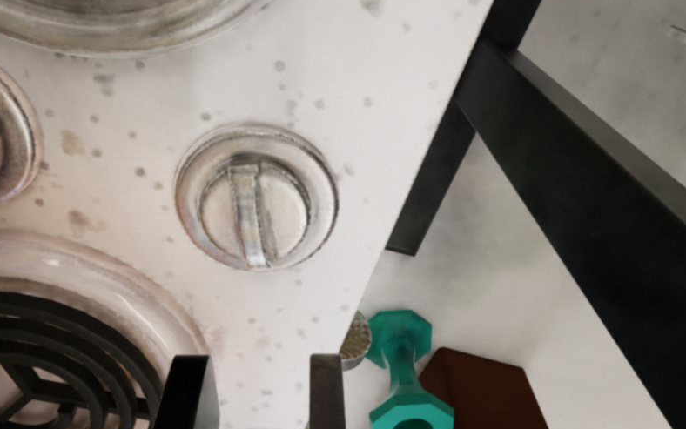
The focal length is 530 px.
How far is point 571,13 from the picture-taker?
2.297 ft

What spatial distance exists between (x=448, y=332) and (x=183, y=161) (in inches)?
35.72

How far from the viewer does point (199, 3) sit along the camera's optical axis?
129mm

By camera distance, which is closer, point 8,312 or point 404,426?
point 8,312

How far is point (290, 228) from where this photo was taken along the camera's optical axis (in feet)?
0.547

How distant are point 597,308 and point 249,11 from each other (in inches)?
11.87

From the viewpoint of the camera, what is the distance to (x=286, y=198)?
6.35 inches

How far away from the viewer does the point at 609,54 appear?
0.732 m

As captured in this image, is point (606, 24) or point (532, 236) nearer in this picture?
point (606, 24)

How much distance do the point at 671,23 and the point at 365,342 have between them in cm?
68.4

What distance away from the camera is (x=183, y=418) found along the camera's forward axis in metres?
0.091

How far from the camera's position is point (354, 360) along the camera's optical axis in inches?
10.43

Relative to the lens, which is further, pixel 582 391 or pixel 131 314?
pixel 582 391

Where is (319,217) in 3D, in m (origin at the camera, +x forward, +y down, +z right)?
(0.171, 0.001, -0.008)

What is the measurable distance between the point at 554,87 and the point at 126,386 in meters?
0.464

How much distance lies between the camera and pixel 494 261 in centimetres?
91.7

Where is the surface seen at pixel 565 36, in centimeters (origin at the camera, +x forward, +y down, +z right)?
(71.6, -23.6, 29.4)
